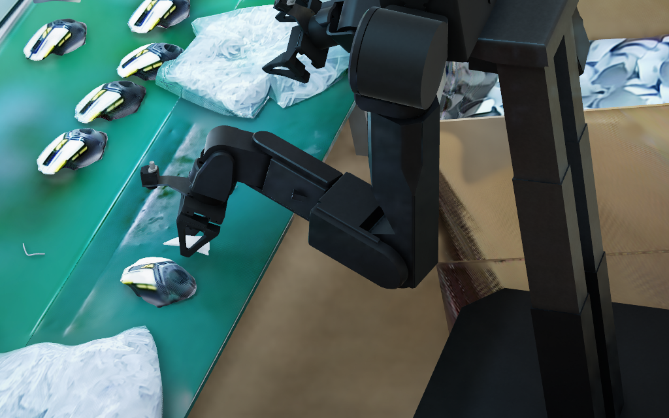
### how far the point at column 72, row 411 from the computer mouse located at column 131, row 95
Just about 0.74 m.

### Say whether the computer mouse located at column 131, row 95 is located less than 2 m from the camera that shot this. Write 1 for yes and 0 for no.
0

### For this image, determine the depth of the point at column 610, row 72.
Around 4.04 m.

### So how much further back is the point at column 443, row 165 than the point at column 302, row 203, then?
Depth difference is 0.54 m.

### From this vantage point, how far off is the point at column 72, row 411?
Approximately 3.23 m.

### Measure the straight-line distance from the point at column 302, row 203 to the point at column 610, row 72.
0.92 m or so.

